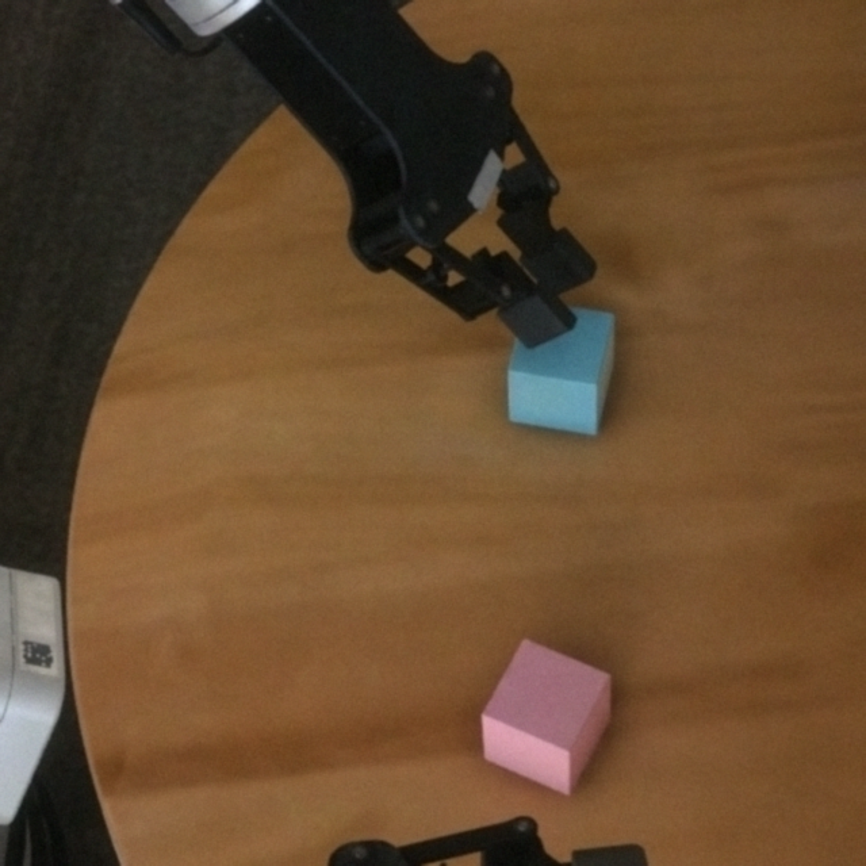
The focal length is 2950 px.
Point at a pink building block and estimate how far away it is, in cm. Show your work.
Pixel: (548, 701)
Endpoints: (521, 774), (572, 657)
Span in pixels = √((572 - 521)² + (774 - 657)²) = 128 px
Actual span ≈ 4.1 cm
Distance from the camera = focal length × actual span / span in pixels = 2950 × 4.1 / 128 = 94.5 cm
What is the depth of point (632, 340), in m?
1.013
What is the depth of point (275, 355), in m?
1.016
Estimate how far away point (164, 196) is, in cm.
203.0
